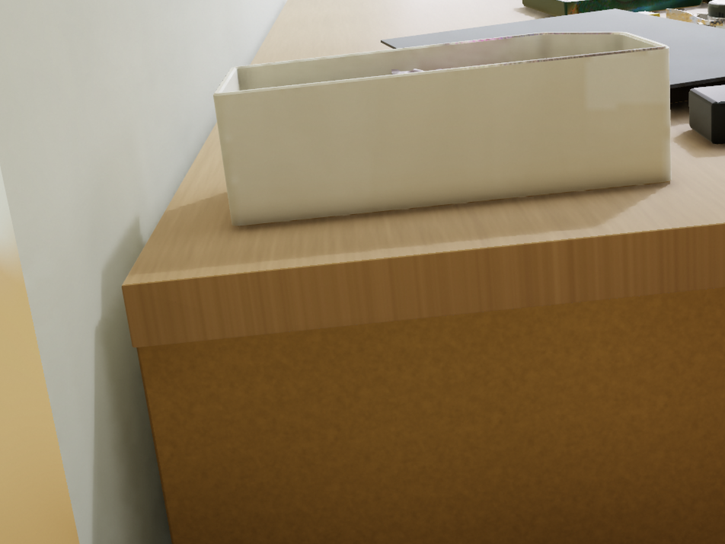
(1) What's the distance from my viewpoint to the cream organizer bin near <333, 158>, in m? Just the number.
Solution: 0.449
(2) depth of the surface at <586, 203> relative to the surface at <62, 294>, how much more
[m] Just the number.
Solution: 0.080
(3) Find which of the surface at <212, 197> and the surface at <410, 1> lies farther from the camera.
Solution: surface at <410, 1>
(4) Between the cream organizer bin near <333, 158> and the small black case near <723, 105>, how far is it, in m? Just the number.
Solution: 0.185
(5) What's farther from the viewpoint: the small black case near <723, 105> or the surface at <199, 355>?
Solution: small black case near <723, 105>
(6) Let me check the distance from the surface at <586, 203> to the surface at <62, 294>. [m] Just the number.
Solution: 0.207
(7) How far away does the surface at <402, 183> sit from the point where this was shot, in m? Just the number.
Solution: 0.453
